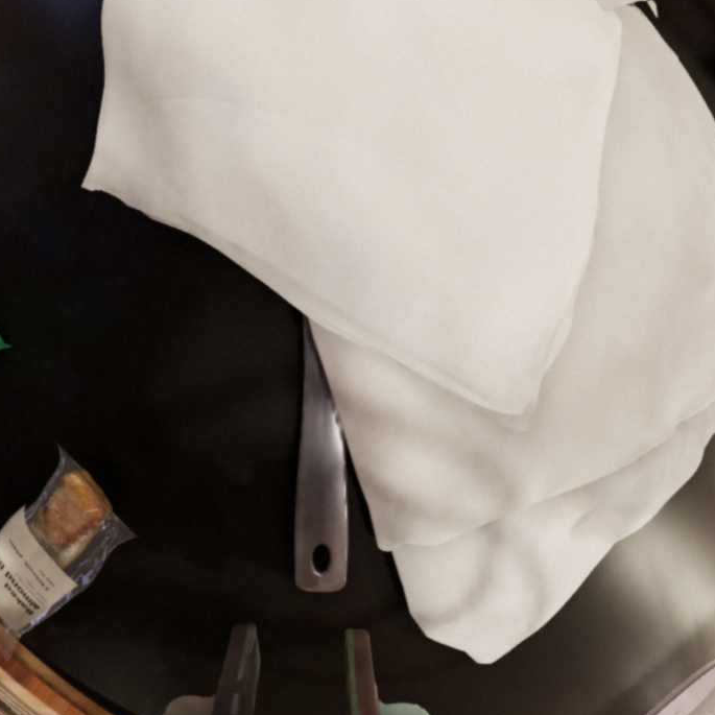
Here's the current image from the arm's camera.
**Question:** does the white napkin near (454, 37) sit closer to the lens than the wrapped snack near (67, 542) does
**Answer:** Yes

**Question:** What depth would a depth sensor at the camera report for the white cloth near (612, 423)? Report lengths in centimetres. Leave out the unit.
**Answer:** 10.5

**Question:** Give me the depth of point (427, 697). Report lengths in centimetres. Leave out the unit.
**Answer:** 14.7

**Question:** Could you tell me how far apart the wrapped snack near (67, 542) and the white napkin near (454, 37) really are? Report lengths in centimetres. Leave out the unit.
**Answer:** 19.2

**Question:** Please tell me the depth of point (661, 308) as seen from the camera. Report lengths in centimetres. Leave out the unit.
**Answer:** 10.7

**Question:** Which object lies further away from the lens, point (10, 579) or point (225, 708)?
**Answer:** point (10, 579)

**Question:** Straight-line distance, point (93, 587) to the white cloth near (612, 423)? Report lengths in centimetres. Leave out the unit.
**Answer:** 21.7

